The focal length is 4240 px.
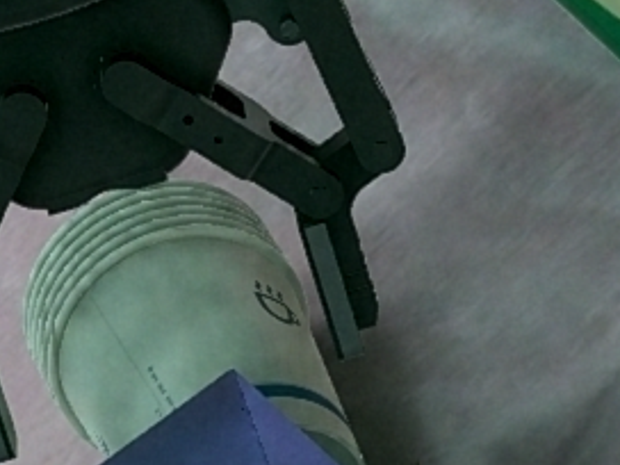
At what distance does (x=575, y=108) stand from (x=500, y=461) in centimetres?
13.3

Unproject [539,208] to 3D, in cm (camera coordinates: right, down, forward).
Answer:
(6.2, -0.6, 114.2)

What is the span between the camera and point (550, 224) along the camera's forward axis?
113.3 cm

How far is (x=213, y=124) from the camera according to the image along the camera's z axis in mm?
1037

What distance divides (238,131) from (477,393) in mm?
109

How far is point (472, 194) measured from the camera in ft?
3.834

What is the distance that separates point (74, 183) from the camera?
1.046m

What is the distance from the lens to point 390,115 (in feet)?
3.428

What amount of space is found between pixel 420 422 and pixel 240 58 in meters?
0.236

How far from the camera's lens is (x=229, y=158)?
1040mm

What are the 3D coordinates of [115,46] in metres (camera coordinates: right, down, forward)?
(-0.048, -0.045, 1.036)

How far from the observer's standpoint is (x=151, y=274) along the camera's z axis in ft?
3.639

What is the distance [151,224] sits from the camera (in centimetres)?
112.2

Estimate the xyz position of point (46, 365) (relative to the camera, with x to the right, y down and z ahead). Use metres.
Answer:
(-0.070, 0.036, 1.132)

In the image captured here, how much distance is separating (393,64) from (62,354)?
0.173 metres

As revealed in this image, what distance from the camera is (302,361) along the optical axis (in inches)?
42.85
